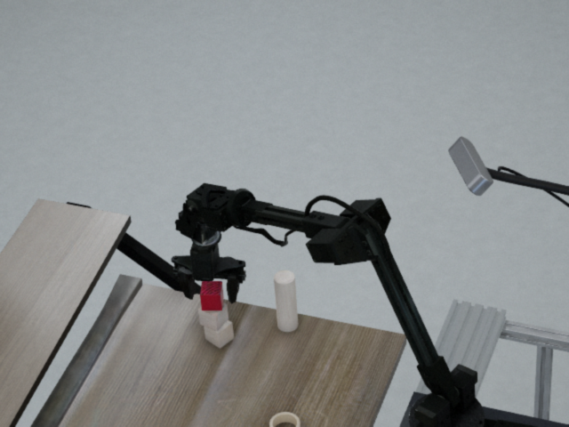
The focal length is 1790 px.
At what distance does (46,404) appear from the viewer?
2438mm

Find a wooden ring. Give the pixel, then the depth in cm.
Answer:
(295, 422), 238.6 cm

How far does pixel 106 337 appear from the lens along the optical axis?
2.532 m

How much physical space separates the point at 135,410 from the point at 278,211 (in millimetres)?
364

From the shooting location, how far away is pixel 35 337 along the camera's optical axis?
2.360 metres

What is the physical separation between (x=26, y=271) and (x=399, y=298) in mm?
566

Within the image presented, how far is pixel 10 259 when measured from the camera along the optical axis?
2.485 metres

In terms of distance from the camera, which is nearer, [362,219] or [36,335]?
[362,219]

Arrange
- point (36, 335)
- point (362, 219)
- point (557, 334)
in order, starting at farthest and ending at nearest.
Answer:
point (557, 334), point (36, 335), point (362, 219)

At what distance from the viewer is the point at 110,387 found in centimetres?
246.8

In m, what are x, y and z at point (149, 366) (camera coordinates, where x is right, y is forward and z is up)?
(-0.188, 2.496, -0.213)

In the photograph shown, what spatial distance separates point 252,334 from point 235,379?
0.090 m

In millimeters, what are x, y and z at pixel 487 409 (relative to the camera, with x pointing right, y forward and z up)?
(272, 2393, -263)

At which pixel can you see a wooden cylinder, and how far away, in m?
(286,310), 2.506 m

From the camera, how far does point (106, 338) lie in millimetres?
2532

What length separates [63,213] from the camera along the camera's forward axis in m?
2.555

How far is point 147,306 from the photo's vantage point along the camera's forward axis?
259.1cm

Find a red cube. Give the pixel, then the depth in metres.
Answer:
[212, 296], 2.469 metres

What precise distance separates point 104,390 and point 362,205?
494mm

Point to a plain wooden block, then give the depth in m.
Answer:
(210, 334), 2.514 m
